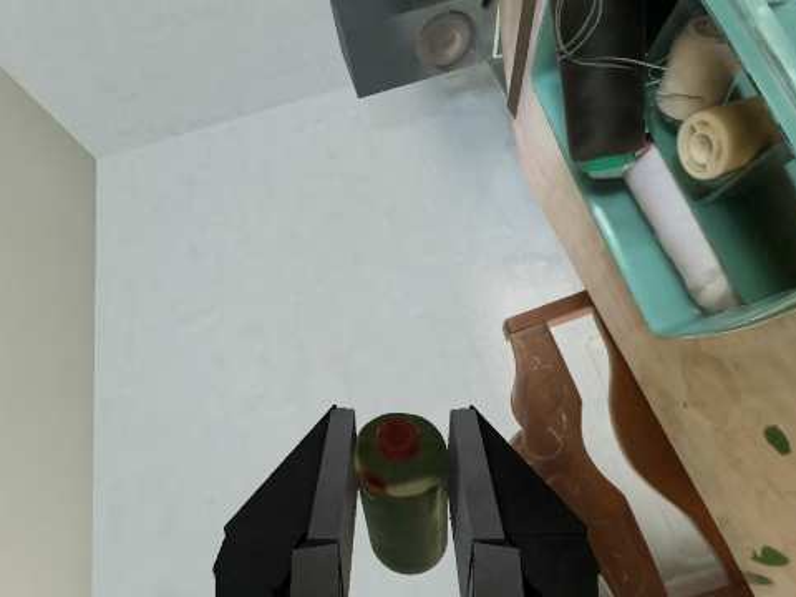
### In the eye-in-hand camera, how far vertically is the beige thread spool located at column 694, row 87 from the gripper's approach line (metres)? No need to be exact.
up 0.08

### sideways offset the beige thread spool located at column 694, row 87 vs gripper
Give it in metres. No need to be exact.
right 0.16

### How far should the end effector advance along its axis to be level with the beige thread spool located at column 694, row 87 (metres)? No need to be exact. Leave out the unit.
0.18

